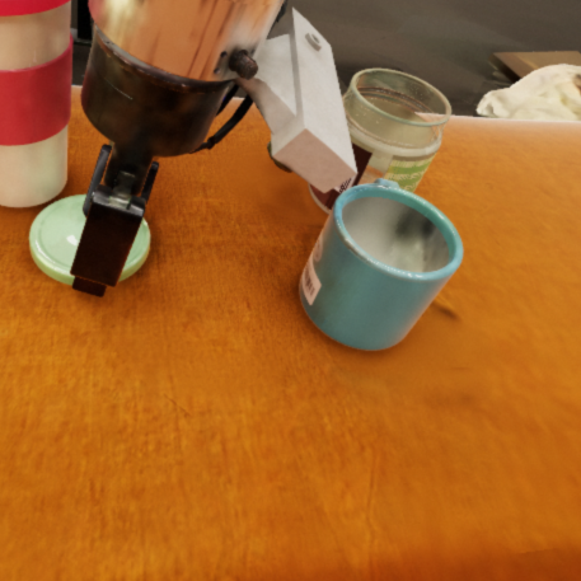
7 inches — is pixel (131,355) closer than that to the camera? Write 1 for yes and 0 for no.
0
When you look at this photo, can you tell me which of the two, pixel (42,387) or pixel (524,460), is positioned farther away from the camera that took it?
pixel (524,460)
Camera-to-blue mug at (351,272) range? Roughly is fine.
13 inches
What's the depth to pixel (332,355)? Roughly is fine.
15 inches
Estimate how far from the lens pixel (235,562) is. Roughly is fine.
11 inches
